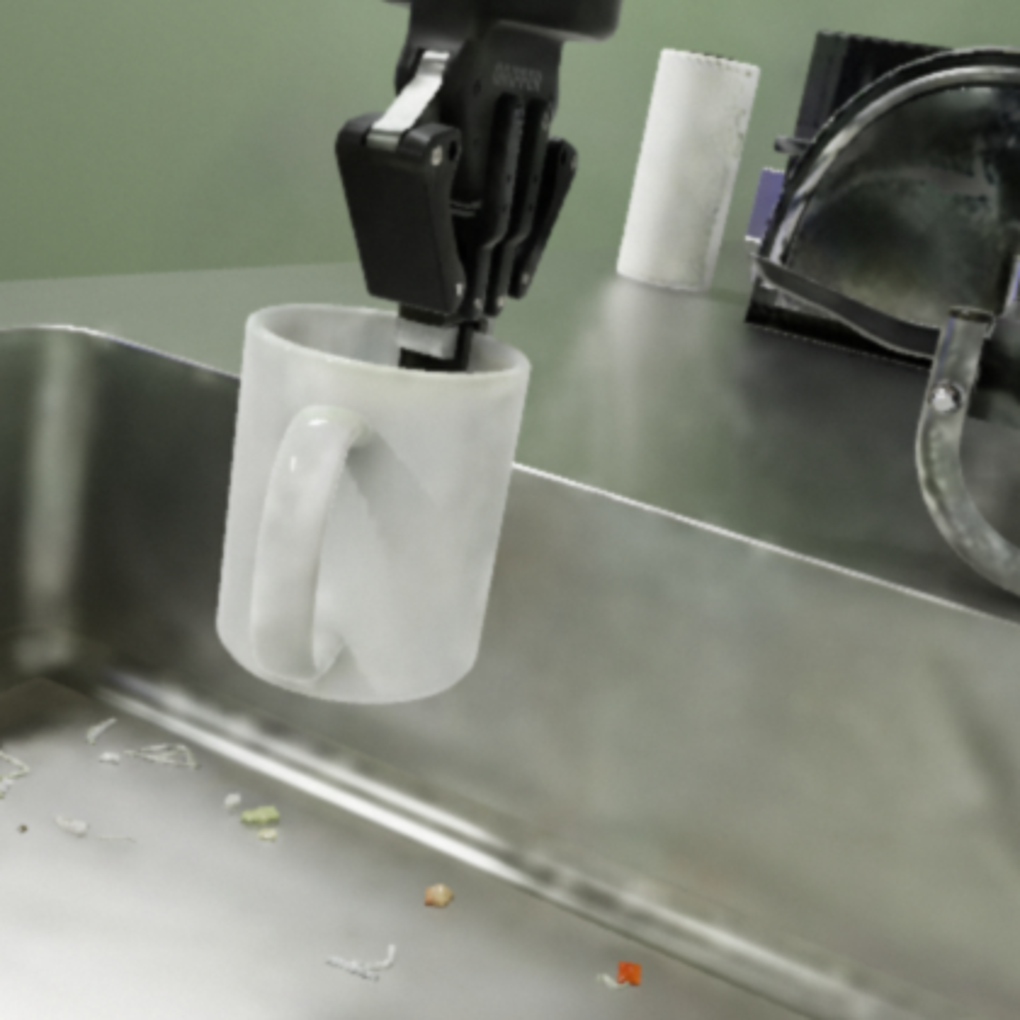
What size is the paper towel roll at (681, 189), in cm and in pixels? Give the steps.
Actual span ≈ 19.2 cm
Opposite edges: (660, 286), (712, 53)
Span in pixels = √((712 − 660)² + (286 − 53)²) = 239 px
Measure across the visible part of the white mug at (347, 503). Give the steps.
Actual span ≈ 8.0 cm
Opposite edges: (231, 492), (502, 519)
Span in pixels = √((502 − 231)² + (519 − 492)²) = 272 px
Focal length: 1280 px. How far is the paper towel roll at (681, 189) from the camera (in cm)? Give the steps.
Distance from the camera = focal length × actual span / span in pixels = 1280 × 19.2 / 239 = 102.8 cm
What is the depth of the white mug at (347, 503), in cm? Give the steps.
Distance from the camera = focal length × actual span / span in pixels = 1280 × 8.0 / 272 = 37.6 cm
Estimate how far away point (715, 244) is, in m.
1.116
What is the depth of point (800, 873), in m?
0.483
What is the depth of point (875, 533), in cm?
50.3
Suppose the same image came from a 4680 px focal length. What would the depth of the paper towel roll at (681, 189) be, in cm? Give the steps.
Distance from the camera = focal length × actual span / span in pixels = 4680 × 19.2 / 239 = 376.0 cm
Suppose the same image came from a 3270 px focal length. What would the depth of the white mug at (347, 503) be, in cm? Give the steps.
Distance from the camera = focal length × actual span / span in pixels = 3270 × 8.0 / 272 = 96.2 cm
